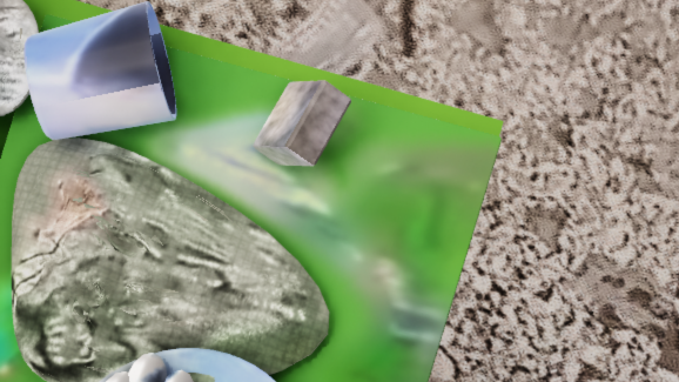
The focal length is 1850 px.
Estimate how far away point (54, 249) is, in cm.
143.4
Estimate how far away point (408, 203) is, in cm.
146.5
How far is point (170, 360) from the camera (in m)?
1.400
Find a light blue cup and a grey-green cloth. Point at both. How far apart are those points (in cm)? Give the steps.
Light blue cup: pixel (115, 49), depth ≈ 140.7 cm
Grey-green cloth: pixel (146, 267), depth ≈ 141.6 cm
Difference in the image plane ≈ 16.7 cm
Depth difference = 141.6 − 140.7 = 0.9 cm
Total distance = √(difference in the image plane² + depth difference²) = √(16.7² + 0.9²) = 16.7 cm
